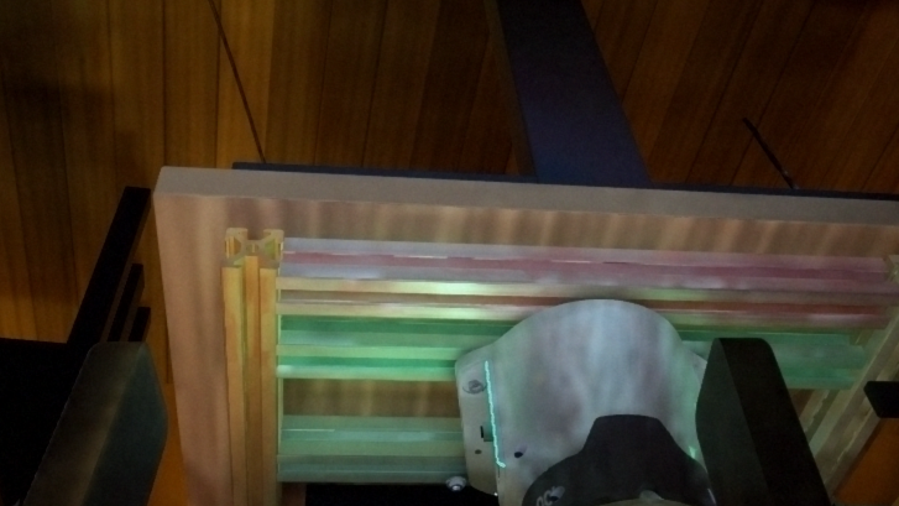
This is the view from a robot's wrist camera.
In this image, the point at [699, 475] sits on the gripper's right.
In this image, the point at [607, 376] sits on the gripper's right.
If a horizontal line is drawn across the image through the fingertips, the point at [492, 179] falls above it.
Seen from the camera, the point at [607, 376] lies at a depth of 56.6 centimetres.
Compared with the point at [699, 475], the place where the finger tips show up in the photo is higher.
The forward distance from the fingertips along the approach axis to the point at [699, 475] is 21.4 centimetres.
